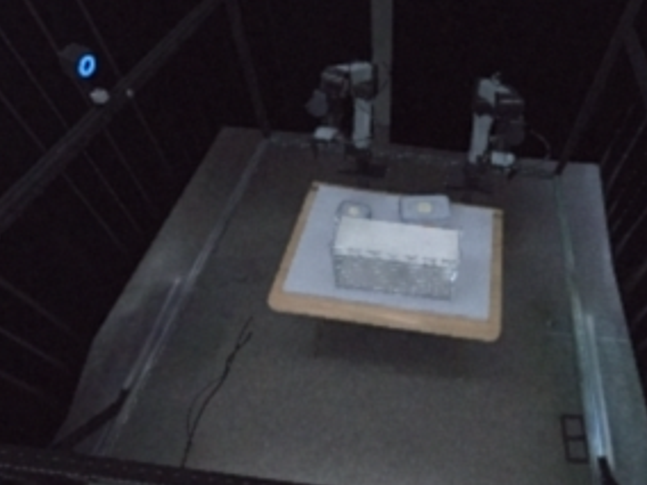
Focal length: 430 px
- Guess how far the spot at (584, 222) is from the lens. Report lengths in cm.
- About 221 centimetres
- Please compute the straight-line distance between the spot at (224, 267) and the spot at (272, 244). Report lengths in cm.
- About 26 centimetres
- How far off is the spot at (260, 80) from whoever took this picture (cm)?
- About 267 centimetres
